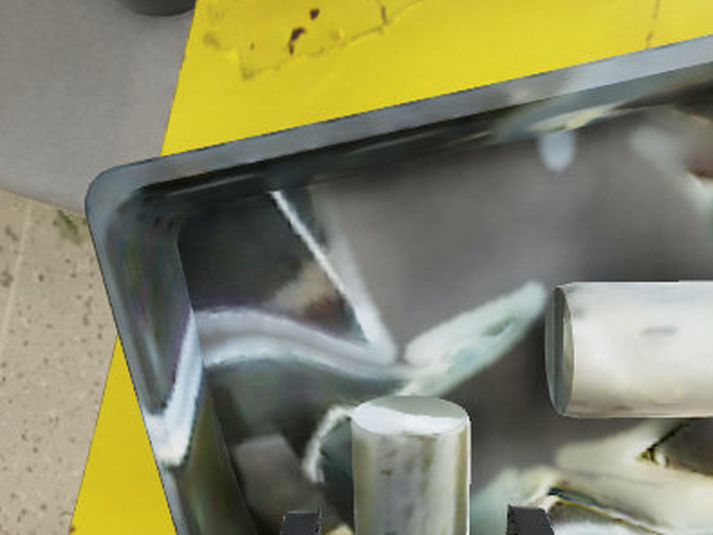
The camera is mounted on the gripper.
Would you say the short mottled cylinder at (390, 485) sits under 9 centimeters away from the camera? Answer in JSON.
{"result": false}

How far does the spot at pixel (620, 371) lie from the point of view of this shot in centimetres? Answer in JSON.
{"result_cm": 14.5}

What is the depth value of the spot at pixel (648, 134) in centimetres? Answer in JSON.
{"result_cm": 17.4}

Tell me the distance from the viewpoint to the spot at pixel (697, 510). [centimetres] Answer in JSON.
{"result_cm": 18.4}

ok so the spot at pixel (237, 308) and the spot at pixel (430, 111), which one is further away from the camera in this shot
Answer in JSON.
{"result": "spot at pixel (237, 308)"}

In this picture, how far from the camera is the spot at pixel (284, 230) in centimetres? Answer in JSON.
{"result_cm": 18.0}

